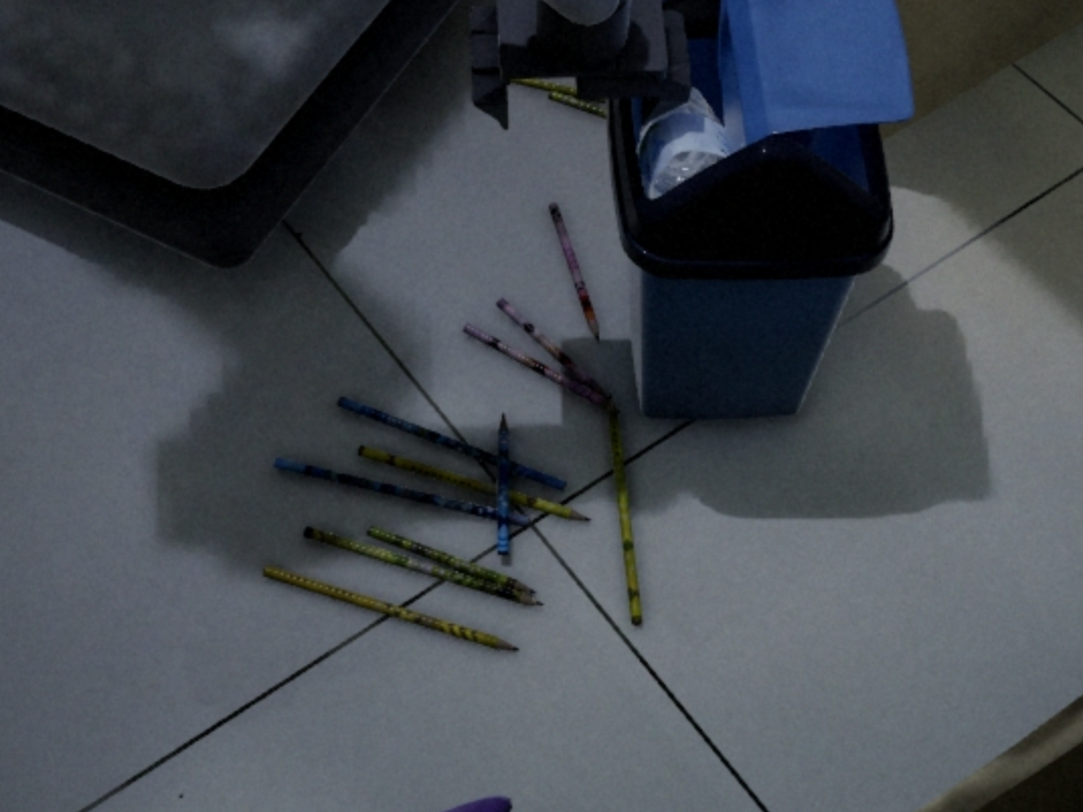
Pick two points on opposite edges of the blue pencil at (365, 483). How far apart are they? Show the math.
Physical size ≈ 16.2 cm
Edge pixels: (275, 462), (497, 515)
Apparent size = √((497 − 275)² + (515 − 462)²) = 228 px
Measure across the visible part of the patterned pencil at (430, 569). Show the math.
Physical size ≈ 17.3 cm
Edge pixels: (303, 531), (544, 605)
Apparent size = √((544 − 303)² + (605 − 531)²) = 252 px
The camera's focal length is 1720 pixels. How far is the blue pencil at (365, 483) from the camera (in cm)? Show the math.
Distance from the camera = focal length × physical size / apparent size = 1720 × 16.2 / 228 = 122.2 cm
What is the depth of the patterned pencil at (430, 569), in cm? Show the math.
Distance from the camera = focal length × physical size / apparent size = 1720 × 17.3 / 252 = 118.1 cm
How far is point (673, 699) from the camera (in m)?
1.127
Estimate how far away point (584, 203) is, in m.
1.381
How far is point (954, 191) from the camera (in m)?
1.408
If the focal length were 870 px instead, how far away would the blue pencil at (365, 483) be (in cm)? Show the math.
Distance from the camera = focal length × physical size / apparent size = 870 × 16.2 / 228 = 61.8 cm
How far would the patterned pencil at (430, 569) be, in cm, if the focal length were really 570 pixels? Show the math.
Distance from the camera = focal length × physical size / apparent size = 570 × 17.3 / 252 = 39.1 cm
